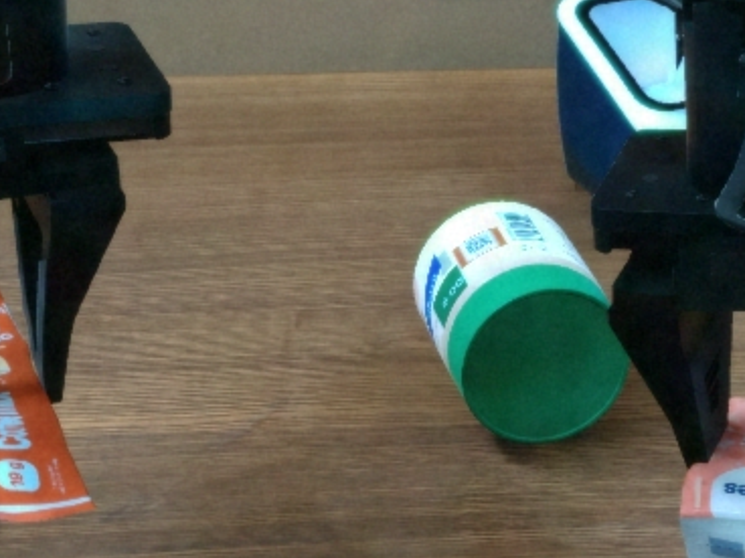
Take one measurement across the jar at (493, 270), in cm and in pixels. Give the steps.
Actual size ≈ 6.4 cm
Endpoints: (419, 314), (562, 231)
Apparent size = sqrt((562 - 419)^2 + (314 - 231)^2) = 165 px
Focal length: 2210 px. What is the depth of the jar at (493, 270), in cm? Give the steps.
Depth = focal length * actual size / apparent size = 2210 * 6.4 / 165 = 85.7 cm
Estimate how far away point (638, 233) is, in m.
0.61
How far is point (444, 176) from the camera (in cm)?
104.7
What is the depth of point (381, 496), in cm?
79.2
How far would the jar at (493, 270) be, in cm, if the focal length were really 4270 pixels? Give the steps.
Depth = focal length * actual size / apparent size = 4270 * 6.4 / 165 = 165.6 cm
